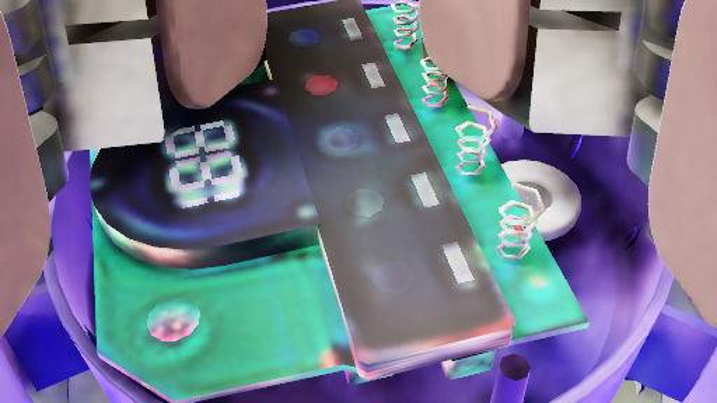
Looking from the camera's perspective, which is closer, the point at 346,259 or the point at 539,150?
the point at 346,259

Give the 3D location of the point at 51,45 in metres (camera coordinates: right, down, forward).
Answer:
(-0.040, -0.020, 0.101)

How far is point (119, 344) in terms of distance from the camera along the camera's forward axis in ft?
0.355

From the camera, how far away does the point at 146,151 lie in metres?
0.128

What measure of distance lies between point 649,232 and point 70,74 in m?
0.076

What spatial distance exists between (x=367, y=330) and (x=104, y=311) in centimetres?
3.9

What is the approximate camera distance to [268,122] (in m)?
0.132

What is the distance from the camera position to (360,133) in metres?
0.130

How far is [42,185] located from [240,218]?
4.1cm

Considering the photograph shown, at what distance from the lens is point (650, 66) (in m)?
0.097

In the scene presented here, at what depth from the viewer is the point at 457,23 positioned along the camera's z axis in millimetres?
122

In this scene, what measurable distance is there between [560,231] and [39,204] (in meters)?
0.097

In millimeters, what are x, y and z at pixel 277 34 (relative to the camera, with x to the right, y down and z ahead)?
(-15, -32, 150)

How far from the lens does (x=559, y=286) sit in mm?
113

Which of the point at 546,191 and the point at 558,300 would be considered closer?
the point at 558,300

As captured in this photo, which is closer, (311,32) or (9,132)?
(9,132)

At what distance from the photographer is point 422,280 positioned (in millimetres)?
109
